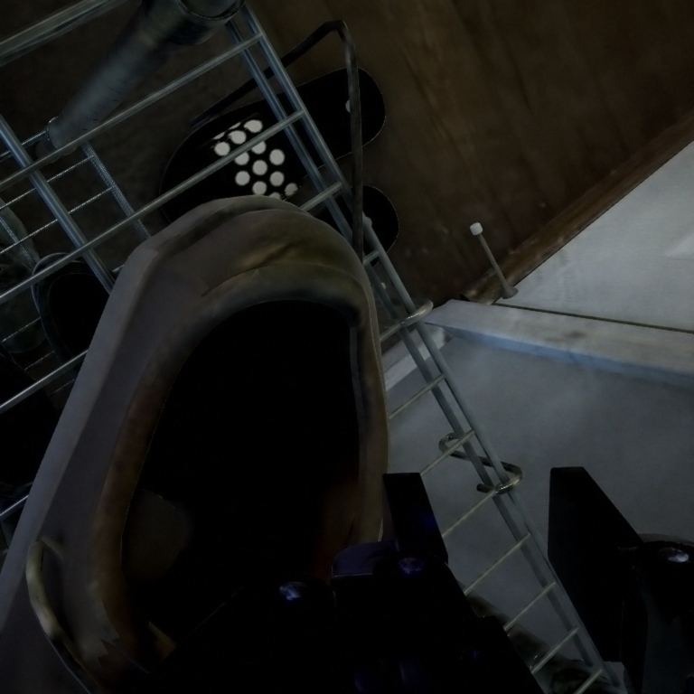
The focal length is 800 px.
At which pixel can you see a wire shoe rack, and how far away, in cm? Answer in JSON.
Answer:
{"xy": [151, 31], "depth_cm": 30.5}

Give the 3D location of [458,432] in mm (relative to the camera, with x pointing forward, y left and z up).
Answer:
(362, -51, -39)

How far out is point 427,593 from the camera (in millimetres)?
116

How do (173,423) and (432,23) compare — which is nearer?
(173,423)

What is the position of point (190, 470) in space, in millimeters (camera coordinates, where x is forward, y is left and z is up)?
(246, 48, -38)

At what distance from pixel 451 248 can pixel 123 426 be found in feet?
2.770

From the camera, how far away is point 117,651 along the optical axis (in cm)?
18.5

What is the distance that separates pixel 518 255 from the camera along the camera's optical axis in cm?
103.5

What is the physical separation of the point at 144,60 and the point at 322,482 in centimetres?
20.0

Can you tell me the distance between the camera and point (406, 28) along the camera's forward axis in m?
0.943

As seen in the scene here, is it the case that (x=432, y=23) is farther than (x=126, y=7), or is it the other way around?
(x=432, y=23)

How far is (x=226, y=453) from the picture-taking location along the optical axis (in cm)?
25.0

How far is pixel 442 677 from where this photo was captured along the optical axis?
9.1 cm

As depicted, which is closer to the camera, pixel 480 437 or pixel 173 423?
pixel 173 423

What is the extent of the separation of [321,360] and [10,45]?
0.137 meters

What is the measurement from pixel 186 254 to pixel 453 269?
808 mm

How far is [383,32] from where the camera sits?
3.057 ft

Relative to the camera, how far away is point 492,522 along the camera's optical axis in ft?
2.046
